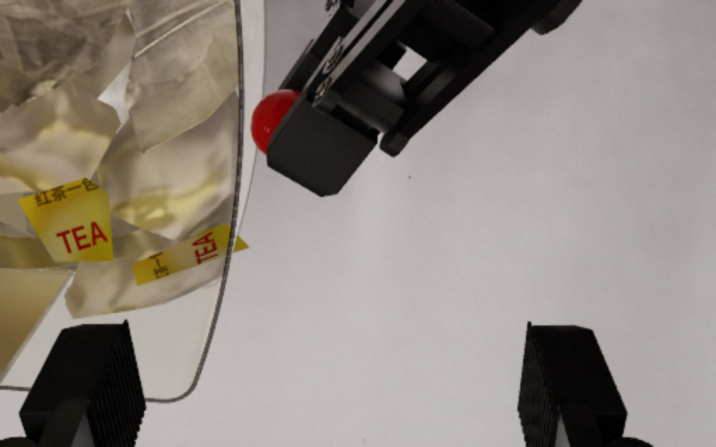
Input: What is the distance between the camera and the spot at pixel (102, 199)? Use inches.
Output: I'd say 7.6 inches.
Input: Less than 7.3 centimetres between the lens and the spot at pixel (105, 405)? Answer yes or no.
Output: no
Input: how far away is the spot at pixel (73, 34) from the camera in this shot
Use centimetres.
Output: Depth: 18.0 centimetres.
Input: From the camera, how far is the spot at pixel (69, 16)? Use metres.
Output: Somewhere near 0.177 metres.
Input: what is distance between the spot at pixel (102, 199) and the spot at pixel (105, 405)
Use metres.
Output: Best guess: 0.099 metres.
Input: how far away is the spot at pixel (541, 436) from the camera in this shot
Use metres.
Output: About 0.105 metres from the camera.
